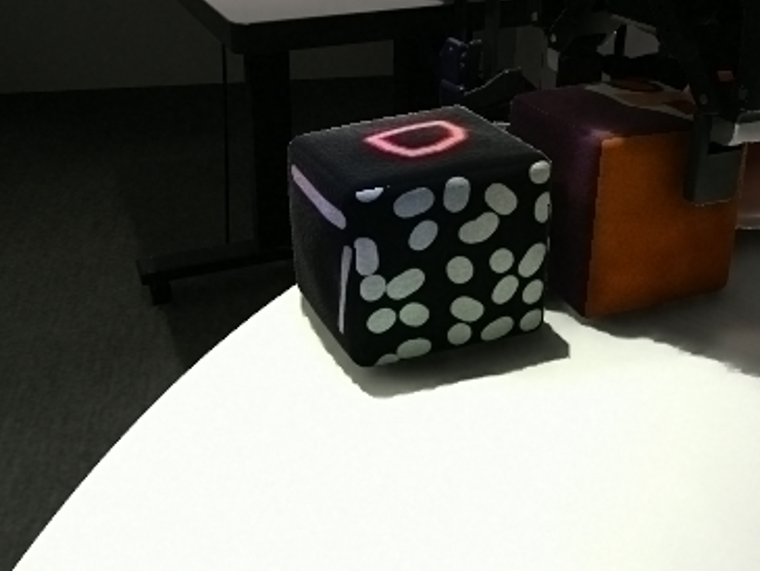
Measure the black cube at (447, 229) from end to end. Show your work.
True size ≈ 10.6 cm
Opposite edges: (293, 257), (549, 211)
Size in pixels = √((549 - 293)² + (257 - 211)²) = 260 px
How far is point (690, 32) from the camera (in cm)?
33.0
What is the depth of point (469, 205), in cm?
32.3
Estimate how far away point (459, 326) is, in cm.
34.2
